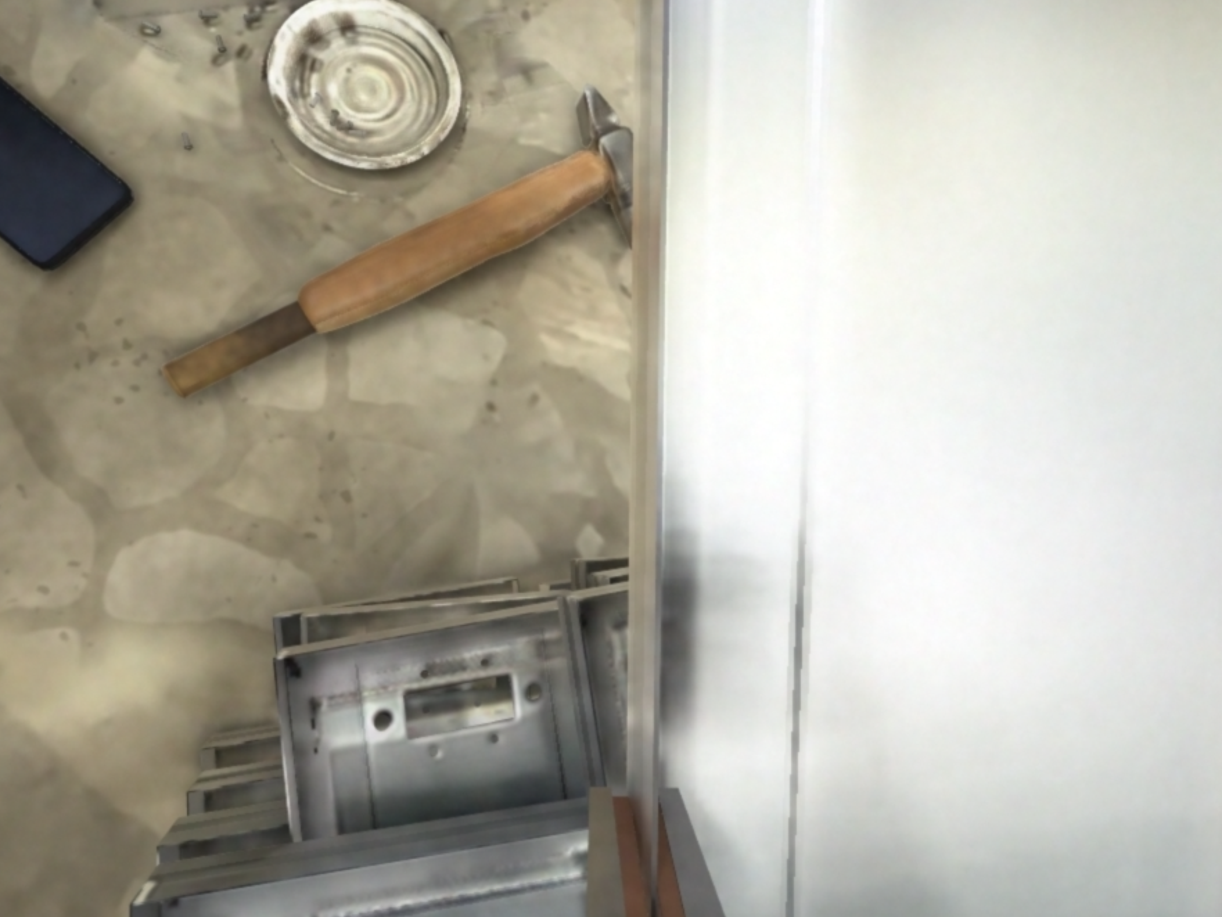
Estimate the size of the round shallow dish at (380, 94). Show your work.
Actual span ≈ 12.6 cm
Edge pixels: (295, 12), (432, 149)
Apparent span = sqrt((432 - 295)^2 + (149 - 12)^2) = 194 px
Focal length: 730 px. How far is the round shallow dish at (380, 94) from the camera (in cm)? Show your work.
Distance = focal length * actual span / apparent span = 730 * 12.6 / 194 = 47.4 cm
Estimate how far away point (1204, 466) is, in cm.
12.5
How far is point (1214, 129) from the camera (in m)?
0.12
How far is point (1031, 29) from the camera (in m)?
0.12
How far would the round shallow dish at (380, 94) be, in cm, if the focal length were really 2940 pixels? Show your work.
Distance = focal length * actual span / apparent span = 2940 * 12.6 / 194 = 190.9 cm
